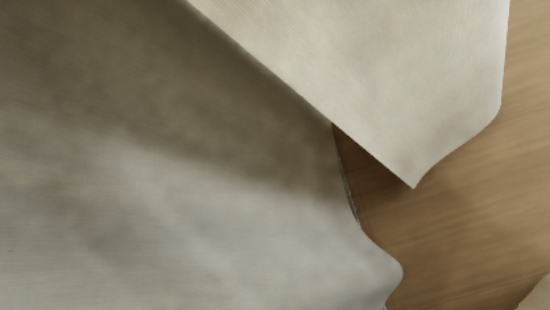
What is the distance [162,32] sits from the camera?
1.956 ft

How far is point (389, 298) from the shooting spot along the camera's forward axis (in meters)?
1.24

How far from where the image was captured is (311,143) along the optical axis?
1.07 m

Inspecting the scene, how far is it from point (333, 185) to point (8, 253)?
89.5 centimetres

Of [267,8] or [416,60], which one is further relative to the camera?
[416,60]

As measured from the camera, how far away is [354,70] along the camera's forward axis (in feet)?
1.75

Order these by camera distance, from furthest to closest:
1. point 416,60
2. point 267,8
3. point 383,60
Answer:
point 416,60, point 383,60, point 267,8

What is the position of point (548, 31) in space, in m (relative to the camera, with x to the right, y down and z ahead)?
(0.340, -0.154, 1.235)

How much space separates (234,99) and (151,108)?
214 mm

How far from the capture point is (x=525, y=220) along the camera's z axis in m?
1.22

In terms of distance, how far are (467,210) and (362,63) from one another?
0.74m

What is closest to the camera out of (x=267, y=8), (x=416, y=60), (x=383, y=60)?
(x=267, y=8)

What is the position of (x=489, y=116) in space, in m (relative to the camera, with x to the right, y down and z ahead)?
(0.251, -0.045, 1.155)

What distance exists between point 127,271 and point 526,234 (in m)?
0.95

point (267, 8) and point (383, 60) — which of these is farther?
point (383, 60)

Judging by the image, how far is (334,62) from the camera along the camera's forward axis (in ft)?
1.60

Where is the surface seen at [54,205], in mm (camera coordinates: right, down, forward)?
(-75, 17, 343)

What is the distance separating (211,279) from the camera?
41.3 cm

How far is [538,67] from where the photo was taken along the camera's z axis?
123.3cm

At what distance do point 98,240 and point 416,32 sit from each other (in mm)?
261

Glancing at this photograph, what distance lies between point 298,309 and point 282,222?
0.18 m

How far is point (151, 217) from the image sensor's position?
17.18 inches
